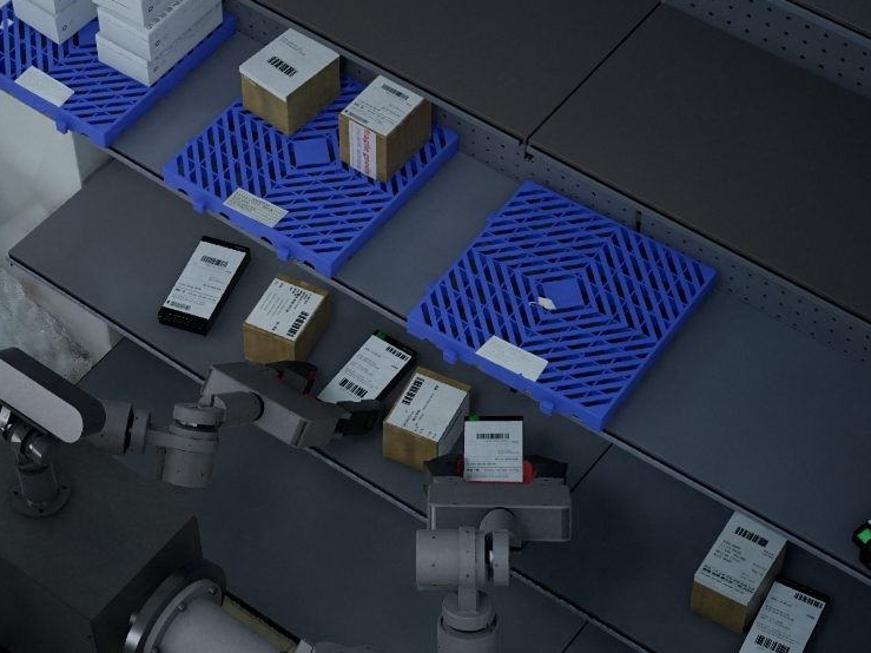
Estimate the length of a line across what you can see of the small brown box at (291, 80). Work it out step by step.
Real size ~ 12.0 cm
Edges: (265, 47), (317, 114)
Size in pixels = sqrt((317 - 265)**2 + (114 - 47)**2) = 85 px
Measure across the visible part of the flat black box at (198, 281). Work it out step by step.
Real size ~ 8.7 cm
Edges: (181, 272), (228, 299)
Size in pixels = sqrt((228 - 181)**2 + (299 - 272)**2) = 54 px
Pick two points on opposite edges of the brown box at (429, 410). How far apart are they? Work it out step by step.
Real size ~ 14.5 cm
Edges: (406, 465), (444, 376)
Size in pixels = sqrt((444 - 406)**2 + (465 - 376)**2) = 97 px
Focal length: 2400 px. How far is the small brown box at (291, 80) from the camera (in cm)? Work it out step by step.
Depth = focal length * real size / size in pixels = 2400 * 12.0 / 85 = 338.8 cm
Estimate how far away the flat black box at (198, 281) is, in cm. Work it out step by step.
Depth = focal length * real size / size in pixels = 2400 * 8.7 / 54 = 386.7 cm
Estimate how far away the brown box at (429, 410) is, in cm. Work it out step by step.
Depth = focal length * real size / size in pixels = 2400 * 14.5 / 97 = 358.8 cm
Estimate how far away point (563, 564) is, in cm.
347.0
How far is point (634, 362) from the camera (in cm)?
308.9
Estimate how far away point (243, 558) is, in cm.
405.7
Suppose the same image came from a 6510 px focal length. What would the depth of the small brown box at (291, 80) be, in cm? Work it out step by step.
Depth = focal length * real size / size in pixels = 6510 * 12.0 / 85 = 919.1 cm
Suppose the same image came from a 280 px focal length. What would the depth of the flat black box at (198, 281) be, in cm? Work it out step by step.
Depth = focal length * real size / size in pixels = 280 * 8.7 / 54 = 45.1 cm
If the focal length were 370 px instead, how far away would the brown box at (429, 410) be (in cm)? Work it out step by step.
Depth = focal length * real size / size in pixels = 370 * 14.5 / 97 = 55.3 cm
